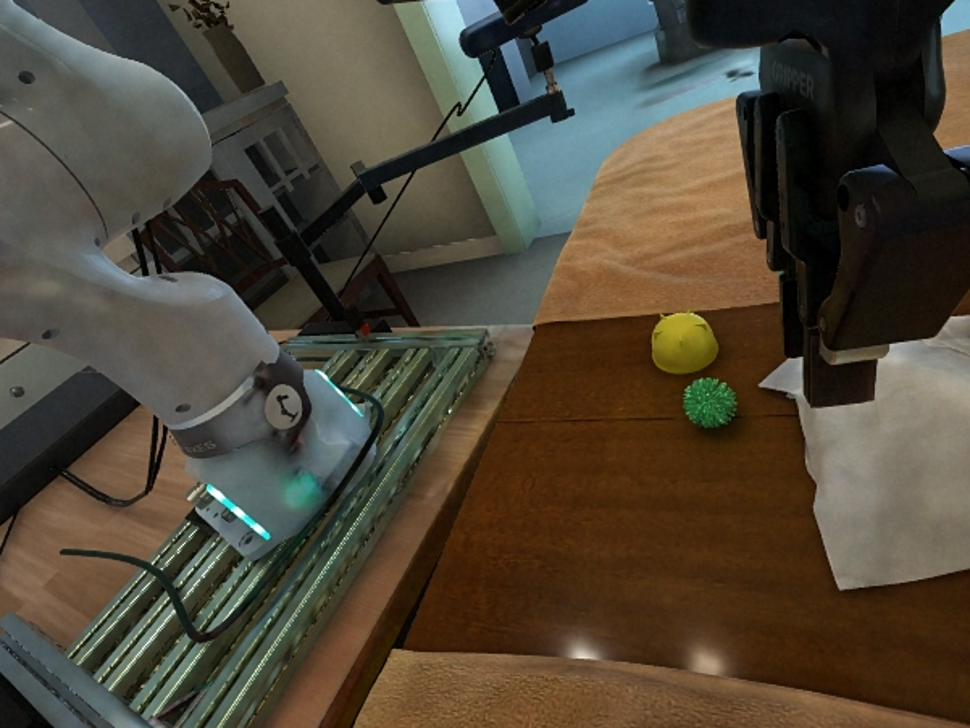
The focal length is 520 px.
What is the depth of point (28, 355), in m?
1.476
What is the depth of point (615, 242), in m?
0.679
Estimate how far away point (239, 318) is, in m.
0.428
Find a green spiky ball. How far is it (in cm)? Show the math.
Pixel: (710, 415)
Endpoints: (684, 402), (735, 402)
Span in the image = 735 - 684 = 51 px
Real span ≈ 3.7 cm
Depth = focal length · real span / span in the image = 520 · 3.7 / 51 = 37.7 cm
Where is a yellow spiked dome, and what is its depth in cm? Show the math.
Pixel: (698, 349)
Endpoints: (652, 349), (713, 335)
Span in the image = √((713 - 652)² + (349 - 335)²) = 63 px
Real span ≈ 5.4 cm
Depth = focal length · real span / span in the image = 520 · 5.4 / 63 = 44.6 cm
